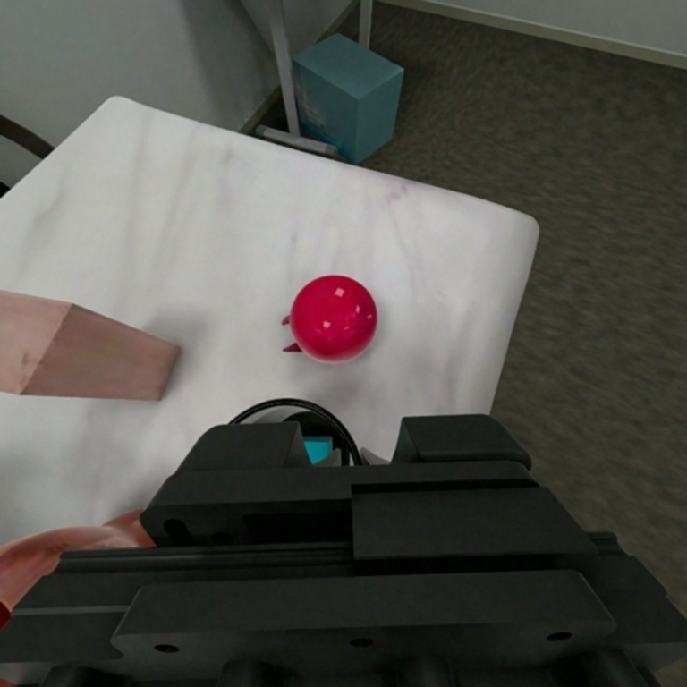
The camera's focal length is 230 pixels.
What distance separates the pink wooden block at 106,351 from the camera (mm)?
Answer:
About 170 millimetres
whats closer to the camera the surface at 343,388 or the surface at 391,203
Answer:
The surface at 343,388
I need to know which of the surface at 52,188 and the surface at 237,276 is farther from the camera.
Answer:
The surface at 52,188
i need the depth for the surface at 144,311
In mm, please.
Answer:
About 256 millimetres
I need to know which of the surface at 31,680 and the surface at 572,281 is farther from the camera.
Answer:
The surface at 572,281
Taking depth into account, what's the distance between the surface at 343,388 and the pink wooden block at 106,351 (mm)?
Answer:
About 193 millimetres
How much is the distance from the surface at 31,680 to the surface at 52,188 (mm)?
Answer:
About 529 millimetres
